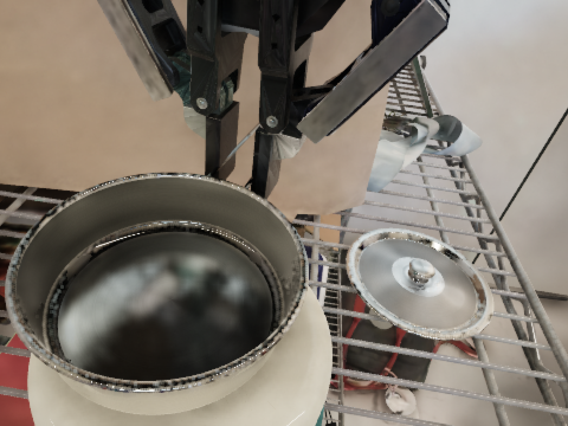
Prompt: What's the camera depth reading for the silver lid near (411, 283)? Use a full sentence.
Response: In this image, the depth of the silver lid near (411, 283) is roughly 27.0 centimeters.

Prompt: Which is closer to the camera if you compare the light blue crumpled sheet near (383, 173) and the round metal container near (212, 271)? Use a full sentence.
Response: Between the light blue crumpled sheet near (383, 173) and the round metal container near (212, 271), the one that comes first in depth is the round metal container.

Prompt: I need to know which is nearer the camera, the surface at (28, 243) or the surface at (335, 25). Use a full sentence.
Response: Comparing the surface at (28, 243) and the surface at (335, 25), the smaller distance from the camera belongs to the surface at (28, 243).

Prompt: The surface at (21, 64) is how far from the camera? Use a full sentence.
Response: In this image, the depth of the surface at (21, 64) is roughly 28.2 centimeters.

Prompt: Quick one: the surface at (77, 160) nearer the lens than the surface at (223, 361)? Yes or no?
Response: No

Prompt: camera to the surface at (265, 124) distance pls
Use a full sentence.
Response: Looking through the camera, the surface at (265, 124) is about 15.9 centimeters away.

